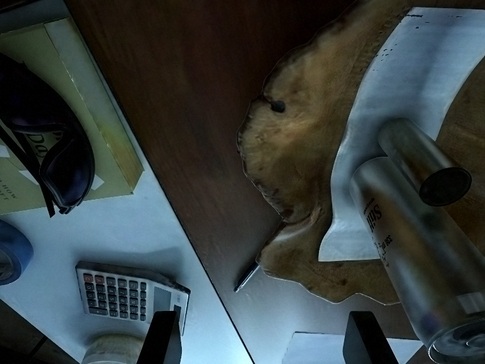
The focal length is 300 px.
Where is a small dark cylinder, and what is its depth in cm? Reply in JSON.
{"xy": [439, 186], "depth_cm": 19.5}
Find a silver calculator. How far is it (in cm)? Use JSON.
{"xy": [151, 287], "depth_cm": 37.8}
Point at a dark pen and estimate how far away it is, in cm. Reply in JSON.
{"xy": [245, 276], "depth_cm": 37.6}
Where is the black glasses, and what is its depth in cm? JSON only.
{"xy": [19, 103], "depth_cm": 19.7}
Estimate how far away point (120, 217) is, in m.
0.332
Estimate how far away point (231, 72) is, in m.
0.243
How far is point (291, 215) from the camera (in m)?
0.265
